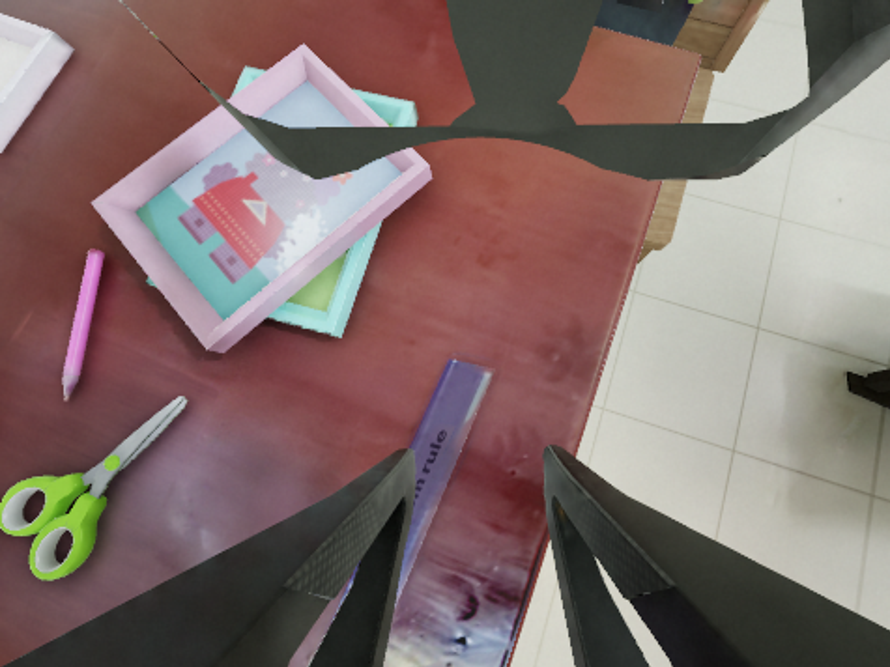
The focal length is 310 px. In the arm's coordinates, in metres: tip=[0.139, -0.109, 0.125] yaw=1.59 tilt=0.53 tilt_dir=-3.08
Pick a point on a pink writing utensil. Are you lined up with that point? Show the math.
Pink writing utensil: pixel (75, 354)
Going straight down, the gripper lands at: (483, 433)
Offset right in the picture ~ -0.280 m
Offset up in the picture ~ 0.053 m
Picture right, in the arm's axes = (cos(yaw), sin(yaw)) = (cos(1.59), sin(1.59)) = (-0.019, 1.000)
Picture up, in the arm's axes = (-sin(yaw), cos(yaw)) = (-1.000, -0.019)
Move = offset right * picture right + offset up * picture up = -0.280 * (-0.019, 1.000) + 0.053 * (-1.000, -0.019) = (-0.048, -0.281) m
New position = tip + move = (0.139, -0.109) + (-0.048, -0.281) = (0.091, -0.390) m
Length of the move = sqrt((-0.048)**2 + (-0.281)**2) = 0.285 m
Lined up (within 0.02 m)? 0.285 >= 0.02, so no
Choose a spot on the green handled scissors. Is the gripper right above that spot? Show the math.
Green handled scissors: pixel (81, 550)
Going straight down, the gripper lands at: (483, 433)
Offset right in the picture ~ -0.247 m
Offset up in the picture ~ -0.070 m
Picture right, in the arm's axes = (cos(yaw), sin(yaw)) = (cos(1.59), sin(1.59)) = (-0.019, 1.000)
Picture up, in the arm's axes = (-sin(yaw), cos(yaw)) = (-1.000, -0.019)
Move = offset right * picture right + offset up * picture up = -0.247 * (-0.019, 1.000) + (-0.070) * (-1.000, -0.019) = (0.075, -0.246) m
New position = tip + move = (0.139, -0.109) + (0.075, -0.246) = (0.214, -0.355) m
Length of the move = sqrt(0.075**2 + (-0.246)**2) = 0.257 m
Lined up (within 0.02 m)? 0.257 >= 0.02, so no
